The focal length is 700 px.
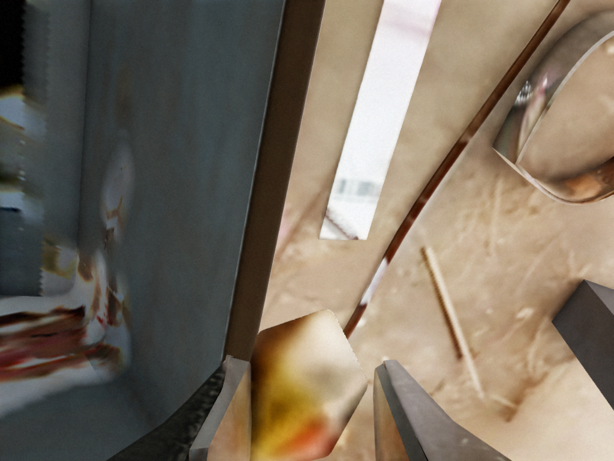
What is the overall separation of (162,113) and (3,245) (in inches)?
7.33

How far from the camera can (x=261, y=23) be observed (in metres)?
0.22

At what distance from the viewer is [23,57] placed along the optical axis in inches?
14.61

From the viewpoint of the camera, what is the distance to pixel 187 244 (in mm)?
285

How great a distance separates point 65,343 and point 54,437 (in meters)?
0.09

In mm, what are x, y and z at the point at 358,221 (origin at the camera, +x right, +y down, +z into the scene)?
(34, -6, 461)

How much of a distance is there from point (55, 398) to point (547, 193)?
0.997 feet

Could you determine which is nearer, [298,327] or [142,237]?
[298,327]

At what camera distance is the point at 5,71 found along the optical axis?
37.3 cm

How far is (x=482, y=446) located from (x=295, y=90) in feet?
0.46

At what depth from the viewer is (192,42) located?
0.26 metres

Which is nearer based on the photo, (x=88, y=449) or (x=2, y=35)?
(x=88, y=449)

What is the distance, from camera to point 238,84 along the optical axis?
0.23m

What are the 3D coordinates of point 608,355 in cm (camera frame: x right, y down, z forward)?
(20.4, 8.4, 47.5)

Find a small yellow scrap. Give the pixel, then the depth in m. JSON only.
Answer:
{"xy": [300, 366], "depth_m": 0.143}

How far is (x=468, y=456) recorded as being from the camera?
0.09 metres

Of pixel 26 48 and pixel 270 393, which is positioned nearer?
pixel 270 393

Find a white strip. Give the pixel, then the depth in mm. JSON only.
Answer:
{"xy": [388, 93], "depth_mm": 418}

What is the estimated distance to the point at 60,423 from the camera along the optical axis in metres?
0.32
